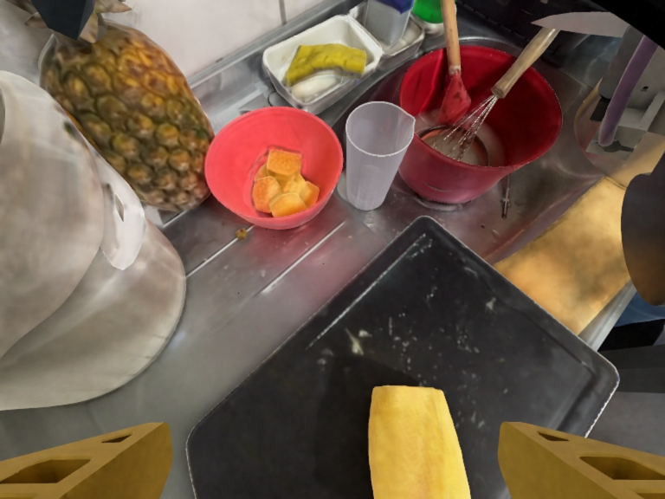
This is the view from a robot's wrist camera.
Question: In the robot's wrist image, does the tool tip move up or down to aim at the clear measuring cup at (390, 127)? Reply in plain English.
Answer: Up, in the image.

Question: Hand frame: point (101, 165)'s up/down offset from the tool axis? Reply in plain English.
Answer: Roughly 84 mm up.

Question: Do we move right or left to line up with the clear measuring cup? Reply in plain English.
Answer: I'm going with right.

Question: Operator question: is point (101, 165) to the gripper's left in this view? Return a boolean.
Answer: true

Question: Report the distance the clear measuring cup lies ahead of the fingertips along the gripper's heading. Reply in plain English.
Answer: Looks like 373 mm.

